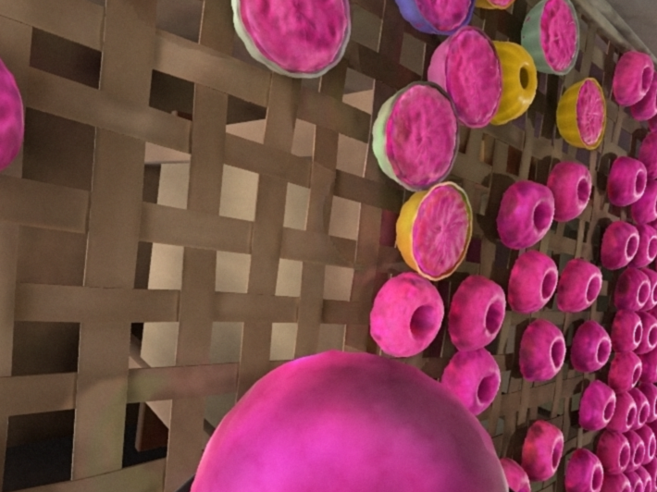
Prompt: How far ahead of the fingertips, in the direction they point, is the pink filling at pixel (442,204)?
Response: ~222 millimeters

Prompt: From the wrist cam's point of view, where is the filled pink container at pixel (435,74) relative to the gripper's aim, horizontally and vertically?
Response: right by 61 millimeters, up by 87 millimeters

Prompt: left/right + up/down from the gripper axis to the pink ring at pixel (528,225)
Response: right by 151 millimeters, down by 27 millimeters

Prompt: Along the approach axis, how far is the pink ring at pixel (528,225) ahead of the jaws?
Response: ~292 millimeters

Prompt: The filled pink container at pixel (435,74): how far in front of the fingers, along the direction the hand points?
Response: ~246 millimeters

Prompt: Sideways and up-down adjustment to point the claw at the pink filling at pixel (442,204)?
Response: right by 66 millimeters, up by 7 millimeters

